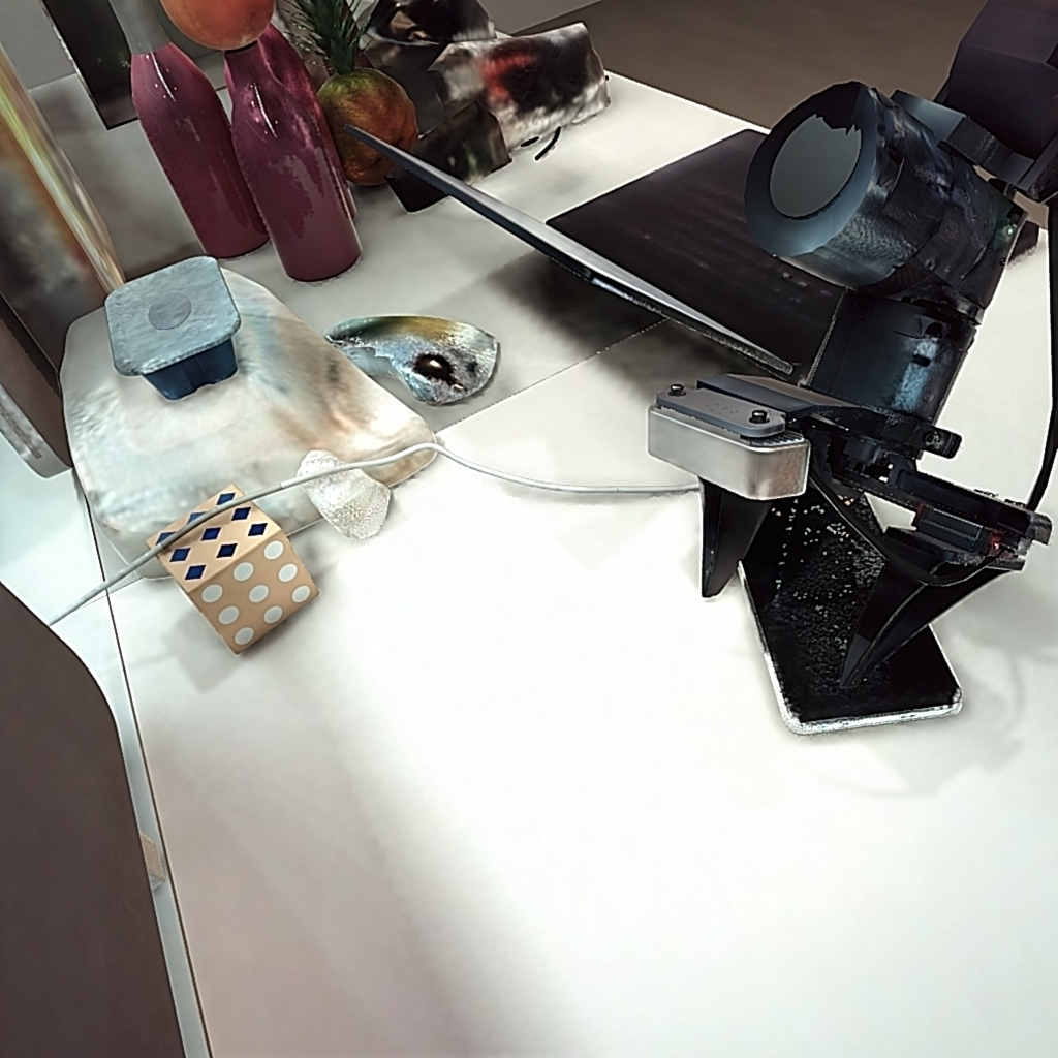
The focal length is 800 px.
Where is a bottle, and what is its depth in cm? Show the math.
Position in the image: (272, 156)
Edge pixels: (244, 178), (325, 143)
Apparent size = sqrt((325 - 244)**2 + (178 - 143)**2) = 88 px
Physical size ~ 7.4 cm
Depth = focal length * physical size / apparent size = 800 * 7.4 / 88 = 67.3 cm
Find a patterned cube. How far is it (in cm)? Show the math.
Position in the image: (255, 569)
Edge pixels: (195, 606), (287, 538)
Apparent size = sqrt((287 - 195)**2 + (606 - 538)**2) = 114 px
Physical size ~ 5.8 cm
Depth = focal length * physical size / apparent size = 800 * 5.8 / 114 = 40.7 cm
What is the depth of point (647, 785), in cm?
36.2
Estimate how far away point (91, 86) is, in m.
1.32
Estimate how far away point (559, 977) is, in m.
0.32
